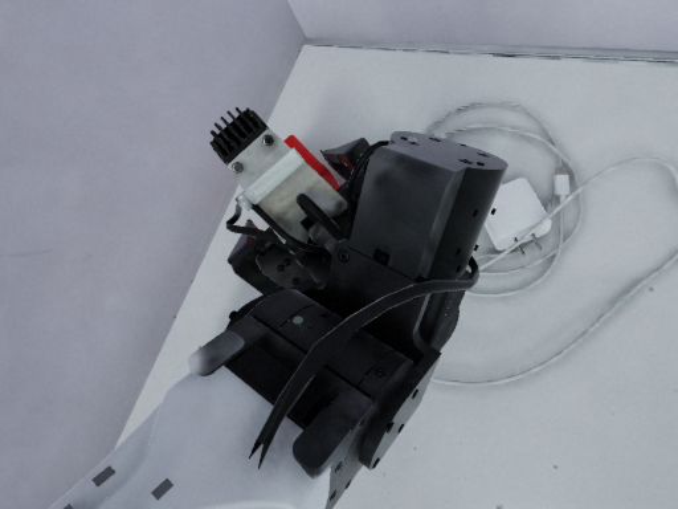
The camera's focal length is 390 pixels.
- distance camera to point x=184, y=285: 43.2 centimeters
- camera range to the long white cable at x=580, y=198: 31.0 centimeters
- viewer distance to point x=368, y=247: 17.7 centimeters
